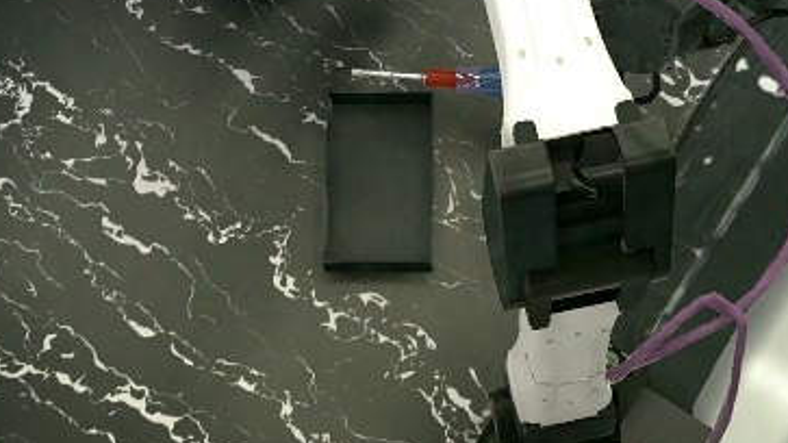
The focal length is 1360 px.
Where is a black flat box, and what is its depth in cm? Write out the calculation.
Position in the image: (387, 157)
Opposite edges: (325, 179), (433, 182)
Size in pixels = √((433 − 325)² + (182 − 179)²) = 108 px
Real size ≈ 9.2 cm
Depth = focal length × real size ÷ size in pixels = 1360 × 9.2 ÷ 108 = 115.9 cm
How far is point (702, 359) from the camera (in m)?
1.108
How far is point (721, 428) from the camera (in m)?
0.899
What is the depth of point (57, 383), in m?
1.112
